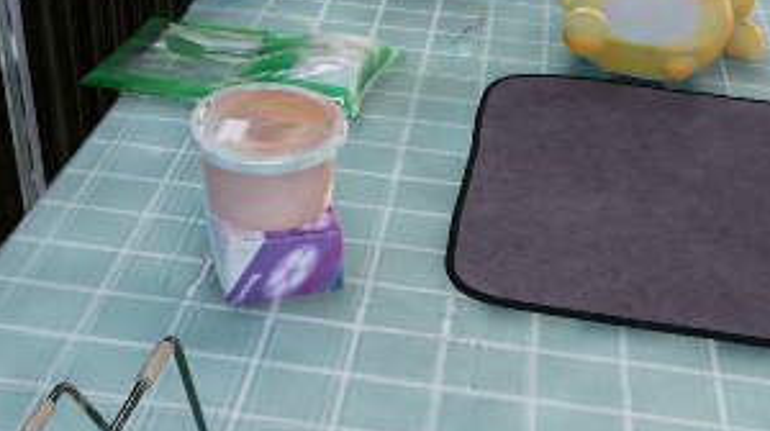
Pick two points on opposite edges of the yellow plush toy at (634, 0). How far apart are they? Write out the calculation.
Physical size ~ 15.3 cm
Edges: (557, 0), (753, 0)
Apparent size = 753 - 557 = 196 px
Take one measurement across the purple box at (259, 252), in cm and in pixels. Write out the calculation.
Physical size ~ 7.7 cm
Edges: (210, 252), (343, 252)
Apparent size = 343 - 210 = 133 px
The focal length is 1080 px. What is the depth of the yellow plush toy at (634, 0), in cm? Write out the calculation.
Depth = focal length * physical size / apparent size = 1080 * 15.3 / 196 = 84.3 cm
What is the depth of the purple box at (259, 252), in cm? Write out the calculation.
Depth = focal length * physical size / apparent size = 1080 * 7.7 / 133 = 62.5 cm
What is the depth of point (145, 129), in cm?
75.8
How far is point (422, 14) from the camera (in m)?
0.943
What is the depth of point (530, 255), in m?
0.643
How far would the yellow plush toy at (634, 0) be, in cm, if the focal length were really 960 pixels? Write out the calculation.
Depth = focal length * physical size / apparent size = 960 * 15.3 / 196 = 74.9 cm
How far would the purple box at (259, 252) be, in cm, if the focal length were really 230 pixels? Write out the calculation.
Depth = focal length * physical size / apparent size = 230 * 7.7 / 133 = 13.3 cm
